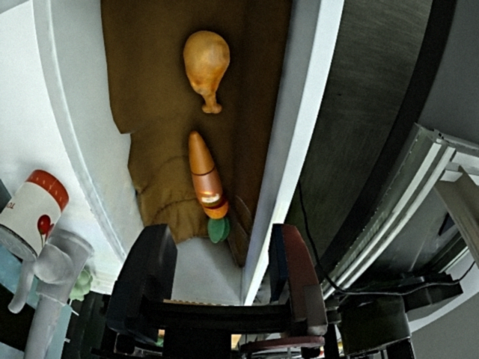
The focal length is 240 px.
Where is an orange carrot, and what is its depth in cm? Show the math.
Position in the image: (212, 195)
Endpoints: (202, 207), (227, 199)
Size in pixels = sqrt((227 - 202)^2 + (207 - 199)^2) = 26 px
True size ≈ 3.4 cm
Distance from the camera = focal length * true size / size in pixels = 240 * 3.4 / 26 = 31.4 cm
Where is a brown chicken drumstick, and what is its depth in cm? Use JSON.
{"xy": [198, 57], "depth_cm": 19.0}
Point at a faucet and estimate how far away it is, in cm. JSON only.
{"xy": [57, 262], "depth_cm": 15.0}
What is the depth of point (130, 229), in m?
0.254
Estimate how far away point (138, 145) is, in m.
0.243
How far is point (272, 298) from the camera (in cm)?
10.2
